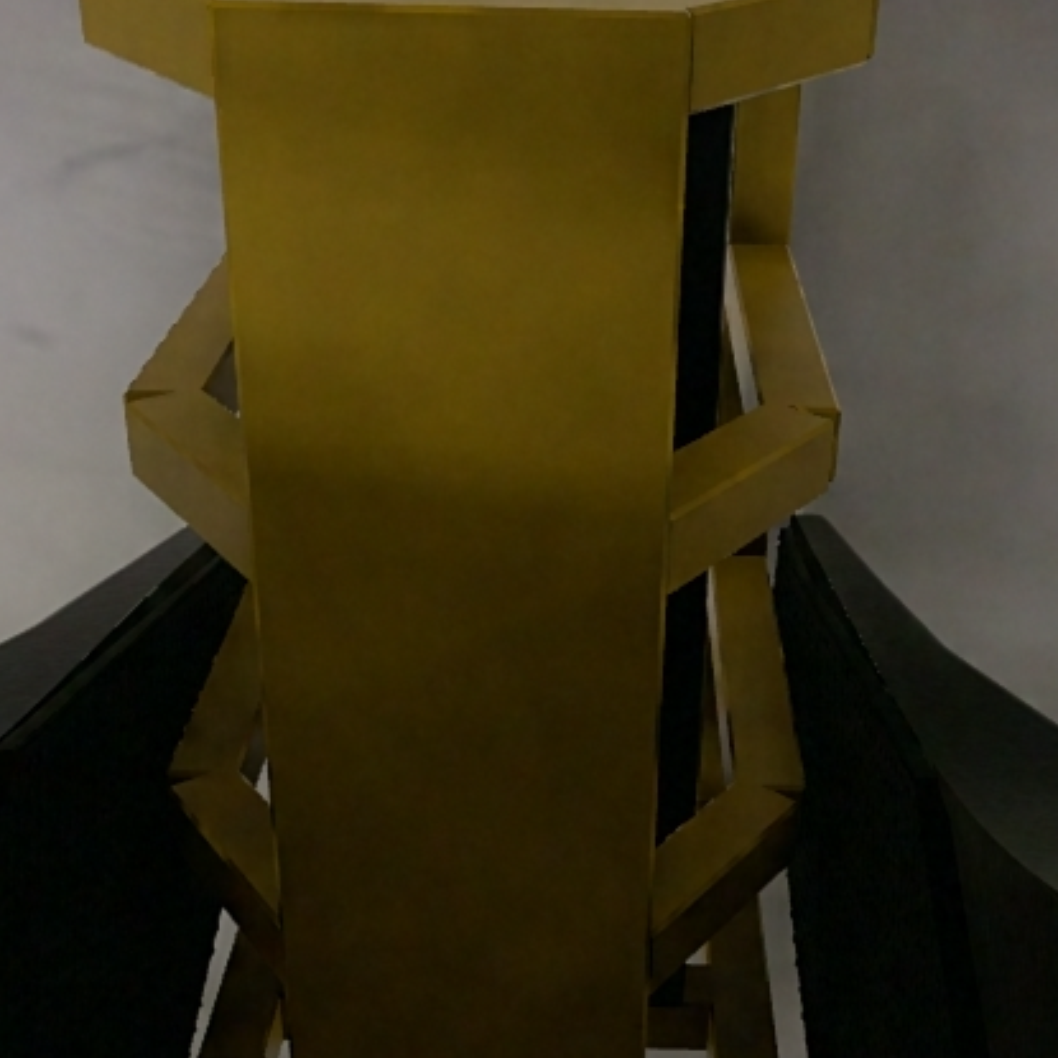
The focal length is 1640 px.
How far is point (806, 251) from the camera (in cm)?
16.5
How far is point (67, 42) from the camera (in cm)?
15.7
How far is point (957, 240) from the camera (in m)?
0.164
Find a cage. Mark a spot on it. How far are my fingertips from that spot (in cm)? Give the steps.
Where the fingertips would meet: pixel (515, 485), depth ≈ 14.3 cm
Cage: pixel (544, 373), depth ≈ 8.2 cm
Ahead = object depth − fingertip depth = 8.2 − 14.3 = -6.1 cm
Right of the fingertips ≈ 0.5 cm
Down from the fingertips ≈ -0.5 cm
Straight-line distance = √(ahead² + right² + down²) = √((-6.1)² + 0.5² + (-0.5)²) = 6.1 cm
